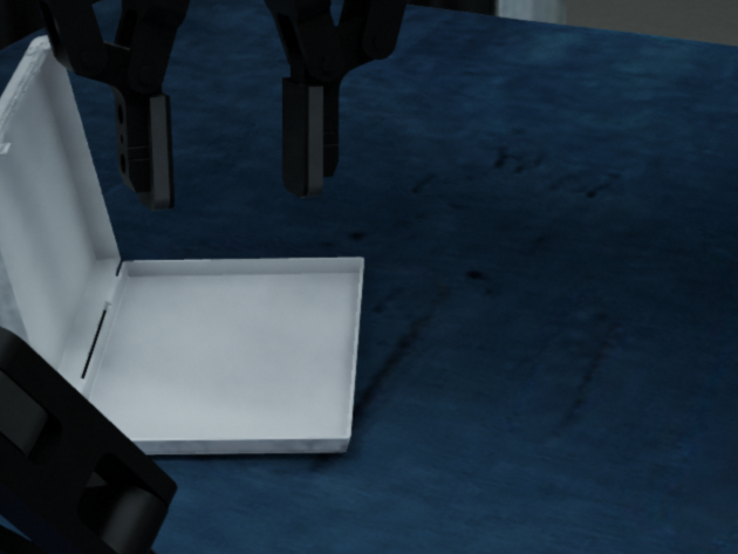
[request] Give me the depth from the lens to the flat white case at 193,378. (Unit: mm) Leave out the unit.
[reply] 701
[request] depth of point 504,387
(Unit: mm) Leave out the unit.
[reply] 693
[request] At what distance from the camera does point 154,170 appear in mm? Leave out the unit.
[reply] 628
